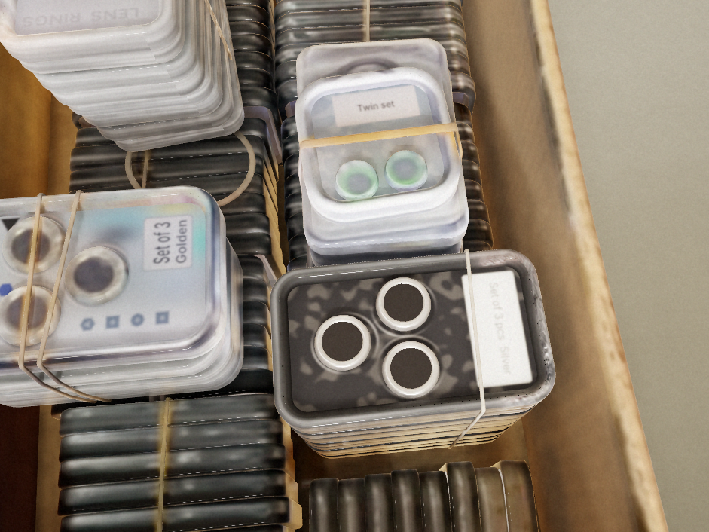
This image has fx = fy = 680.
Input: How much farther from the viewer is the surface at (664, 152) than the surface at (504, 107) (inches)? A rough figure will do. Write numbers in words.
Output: Three inches.
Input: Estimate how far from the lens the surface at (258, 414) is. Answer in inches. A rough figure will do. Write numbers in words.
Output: Ten inches.
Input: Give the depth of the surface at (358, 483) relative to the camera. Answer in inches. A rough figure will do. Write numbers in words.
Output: Nine inches.
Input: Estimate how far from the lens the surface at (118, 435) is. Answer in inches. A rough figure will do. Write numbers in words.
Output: Ten inches.
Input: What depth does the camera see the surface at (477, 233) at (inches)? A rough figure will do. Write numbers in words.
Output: Eleven inches.
